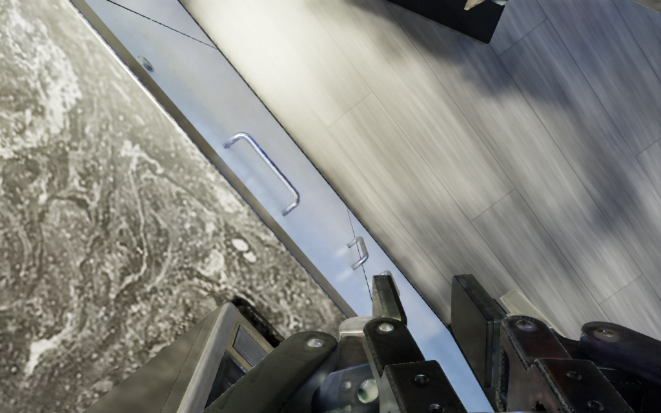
Q: Can you see whether the surface at (545, 63) or the cabinet door at (221, 95) is farther from the camera?
A: surface at (545, 63)
Q: How far off is the surface at (30, 95) from whoever took this picture? In m, please.
A: 0.377
Q: Let me know the depth of the surface at (141, 138). In m, please.
A: 0.389
Q: Tell me: the surface at (654, 391) or the surface at (468, 104), which is nearer the camera?
A: surface at (654, 391)
Q: Work out which of the surface at (612, 376) and the surface at (621, 270) is closer to the camera.
A: surface at (612, 376)
